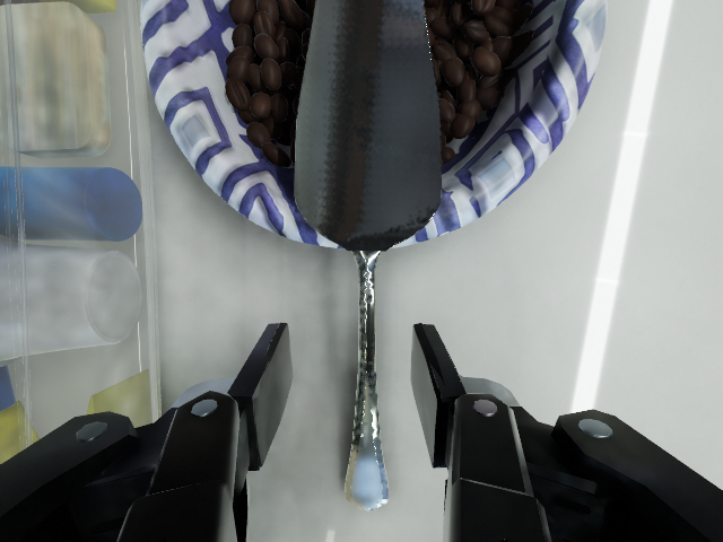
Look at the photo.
Estimate the true distance between the metal spatula located at (343, 103) and the point at (627, 173). Give it in inches. Reply in plain English.
=> 4.6 in or so.
depth of the metal spatula located at (343, 103)
Give it in inches. Reply in plain English.
=> About 4.1 in from the camera.
Give me the direct distance from the point at (294, 398) to the point at (603, 182). Give it in inches. Reply in plain English.
=> Around 6.3 in.
